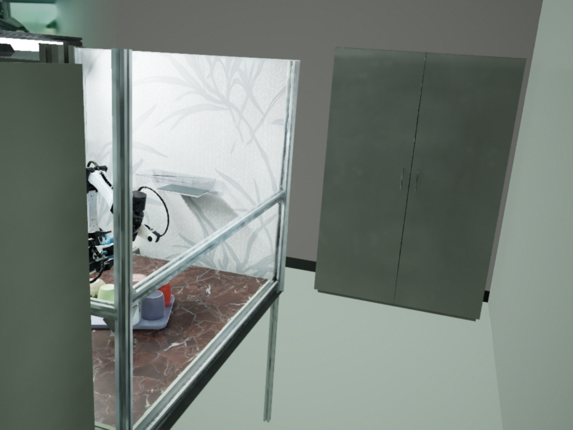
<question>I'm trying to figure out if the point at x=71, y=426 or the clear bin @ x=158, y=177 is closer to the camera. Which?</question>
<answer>the point at x=71, y=426</answer>
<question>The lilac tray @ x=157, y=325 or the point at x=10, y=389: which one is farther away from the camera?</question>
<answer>the lilac tray @ x=157, y=325</answer>
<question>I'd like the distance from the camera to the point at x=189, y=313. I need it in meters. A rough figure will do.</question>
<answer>2.03 meters</answer>
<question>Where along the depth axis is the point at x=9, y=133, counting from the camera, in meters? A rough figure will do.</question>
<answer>0.82 meters</answer>
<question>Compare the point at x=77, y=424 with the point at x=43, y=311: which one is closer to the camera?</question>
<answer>the point at x=43, y=311</answer>
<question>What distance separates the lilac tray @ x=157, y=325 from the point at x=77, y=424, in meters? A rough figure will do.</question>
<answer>0.83 meters</answer>
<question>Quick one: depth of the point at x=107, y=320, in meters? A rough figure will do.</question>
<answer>1.24 meters</answer>
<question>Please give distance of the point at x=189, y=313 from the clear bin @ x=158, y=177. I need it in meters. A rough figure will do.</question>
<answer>0.78 meters</answer>
